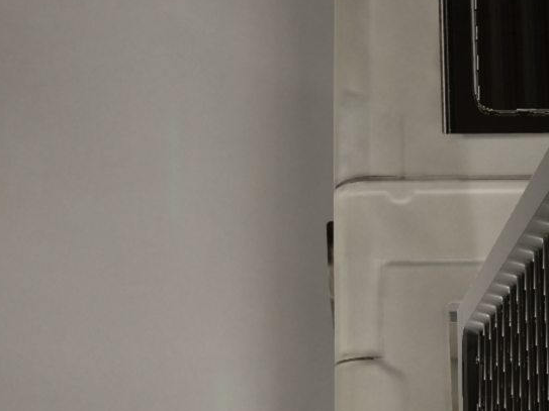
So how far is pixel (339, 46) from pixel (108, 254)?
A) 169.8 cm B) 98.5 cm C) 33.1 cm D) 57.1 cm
C) 33.1 cm
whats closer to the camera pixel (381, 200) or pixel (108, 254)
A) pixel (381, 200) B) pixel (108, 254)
A) pixel (381, 200)
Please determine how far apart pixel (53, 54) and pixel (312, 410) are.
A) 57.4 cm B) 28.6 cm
B) 28.6 cm
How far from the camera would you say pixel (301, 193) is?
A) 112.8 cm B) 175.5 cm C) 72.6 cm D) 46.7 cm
C) 72.6 cm
